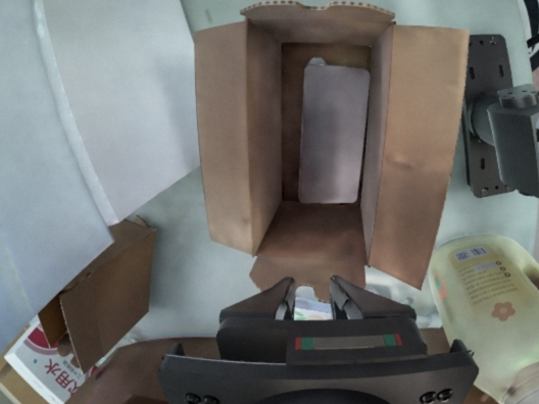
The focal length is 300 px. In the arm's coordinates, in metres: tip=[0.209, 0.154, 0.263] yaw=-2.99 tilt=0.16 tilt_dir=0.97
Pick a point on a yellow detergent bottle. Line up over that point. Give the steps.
Yellow detergent bottle: pixel (513, 312)
Going straight down, the gripper lands at: (327, 183)
Error right in the image ≈ 0.195 m
Error up in the image ≈ -0.067 m
Image right, in the arm's axes = (cos(yaw), sin(yaw)) = (cos(-2.99), sin(-2.99)) = (-0.989, -0.151)
Image up, in the arm's axes = (-sin(yaw), cos(yaw)) = (0.151, -0.989)
Move = error right × image right + error up × image up = 0.195 × (-0.989, -0.151) + (-0.067) × (0.151, -0.989) = (-0.203, 0.037) m
Target = tip + move = (0.209, 0.154) + (-0.203, 0.037) = (0.006, 0.191) m
Length of the move = √((-0.203)² + 0.037²) = 0.206 m
Already lined up (within 0.02 m)? 0.206 ≥ 0.02, so no
